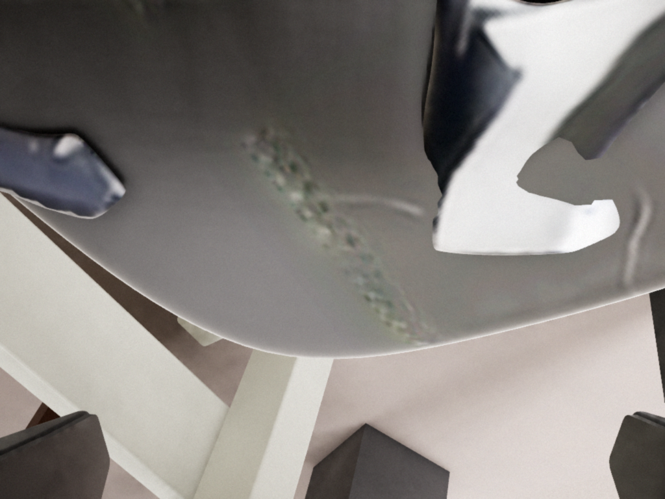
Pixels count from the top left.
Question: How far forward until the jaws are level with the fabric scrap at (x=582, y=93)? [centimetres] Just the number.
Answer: 9.7

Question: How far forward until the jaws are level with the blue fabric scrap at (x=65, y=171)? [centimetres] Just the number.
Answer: 12.4

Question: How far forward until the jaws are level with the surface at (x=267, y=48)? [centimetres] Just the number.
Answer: 12.2

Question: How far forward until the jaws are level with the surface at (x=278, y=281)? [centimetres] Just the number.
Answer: 11.8

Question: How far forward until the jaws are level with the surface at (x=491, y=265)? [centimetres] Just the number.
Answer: 10.5

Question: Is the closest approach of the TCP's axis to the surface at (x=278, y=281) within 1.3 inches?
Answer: no

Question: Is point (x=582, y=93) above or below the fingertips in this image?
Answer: above

